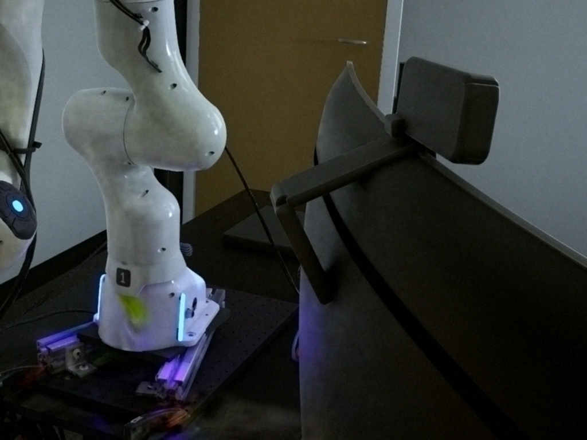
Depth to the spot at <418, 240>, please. ~30.3 cm
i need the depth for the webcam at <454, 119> ~32.3 cm
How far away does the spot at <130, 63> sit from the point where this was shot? ~109.2 cm
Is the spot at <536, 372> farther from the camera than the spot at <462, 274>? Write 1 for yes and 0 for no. 0
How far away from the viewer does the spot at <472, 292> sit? ~25.8 cm
